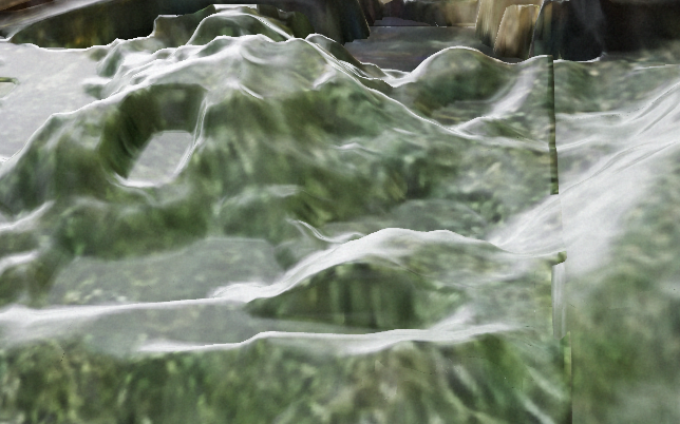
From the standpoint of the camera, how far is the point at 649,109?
63.3 centimetres

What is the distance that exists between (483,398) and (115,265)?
259mm

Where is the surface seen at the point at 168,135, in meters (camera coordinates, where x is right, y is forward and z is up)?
(-0.112, 0.672, 0.050)

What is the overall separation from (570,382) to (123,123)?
0.359 metres

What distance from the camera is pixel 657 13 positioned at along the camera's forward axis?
2.360ft

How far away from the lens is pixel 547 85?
0.693 m

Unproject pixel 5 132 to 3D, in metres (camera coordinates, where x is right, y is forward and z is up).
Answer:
(-0.233, 0.724, 0.056)

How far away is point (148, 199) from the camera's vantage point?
1.984 ft

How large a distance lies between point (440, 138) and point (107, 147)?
206mm

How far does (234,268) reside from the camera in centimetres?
56.9

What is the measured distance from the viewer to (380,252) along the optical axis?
496 mm

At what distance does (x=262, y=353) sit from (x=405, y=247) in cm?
10.1

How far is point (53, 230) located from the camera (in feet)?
1.959

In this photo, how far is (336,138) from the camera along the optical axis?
64.2 cm

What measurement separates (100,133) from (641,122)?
0.333 m

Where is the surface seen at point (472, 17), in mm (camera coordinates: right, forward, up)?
(110, 834, 161)

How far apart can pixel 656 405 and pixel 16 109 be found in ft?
1.734

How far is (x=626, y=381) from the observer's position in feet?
1.352
